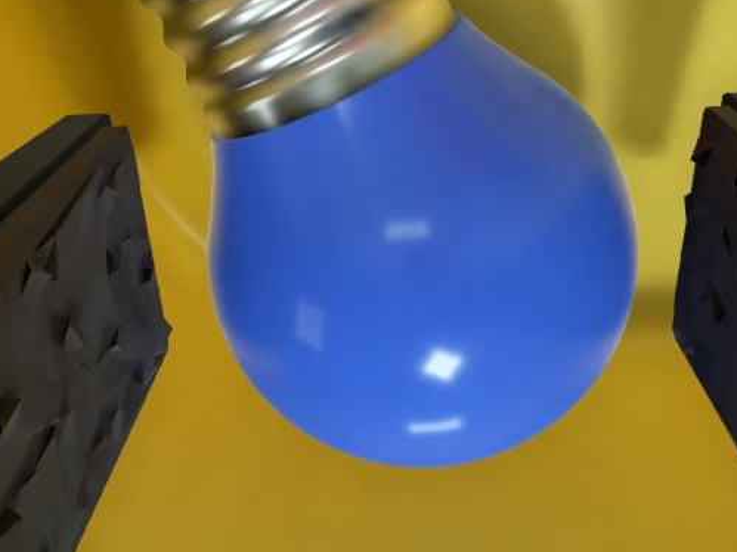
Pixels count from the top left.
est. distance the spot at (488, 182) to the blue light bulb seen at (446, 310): 1.1 centimeters
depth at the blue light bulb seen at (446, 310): 6.6 centimeters
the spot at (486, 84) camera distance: 7.1 centimeters
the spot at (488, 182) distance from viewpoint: 6.7 centimeters
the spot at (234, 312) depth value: 7.6 centimeters
